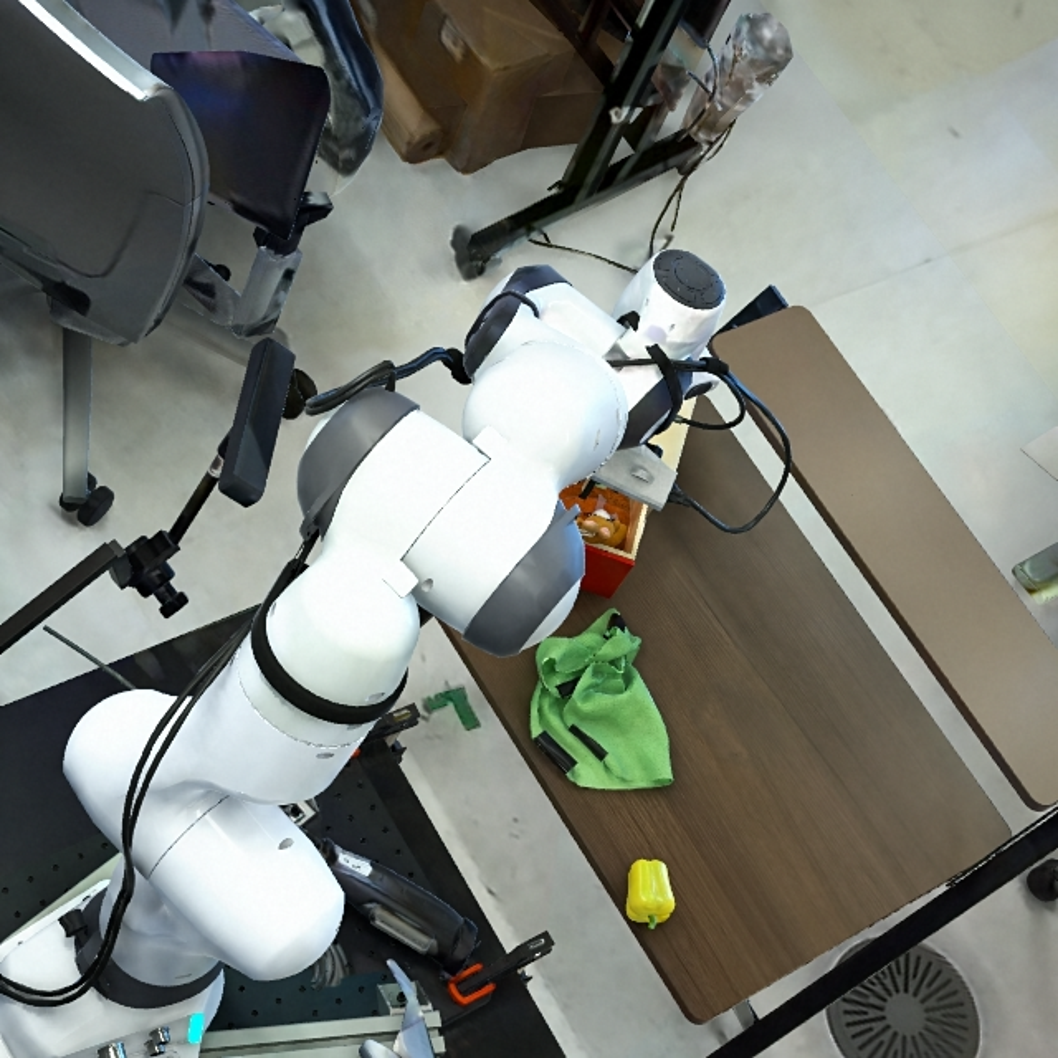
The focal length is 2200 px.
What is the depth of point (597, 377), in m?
1.602
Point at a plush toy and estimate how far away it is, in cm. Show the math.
Pixel: (614, 533)
Edge pixels: (587, 512), (619, 543)
Size in the image = √((619 − 587)² + (543 − 512)²) = 45 px
Physical size ≈ 4.8 cm
Depth = focal length × physical size ÷ size in the image = 2200 × 4.8 ÷ 45 = 234.7 cm
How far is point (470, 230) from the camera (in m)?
3.515
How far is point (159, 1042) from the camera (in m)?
1.857
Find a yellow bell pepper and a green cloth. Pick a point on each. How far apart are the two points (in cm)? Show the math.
Yellow bell pepper: pixel (642, 886), depth ≈ 218.5 cm
Green cloth: pixel (584, 675), depth ≈ 230.0 cm
Difference across the image ≈ 21.0 cm
Depth difference = 230.0 − 218.5 = 11.5 cm
Distance = √(difference across the image² + depth difference²) = √(21.0² + 11.5²) = 23.9 cm
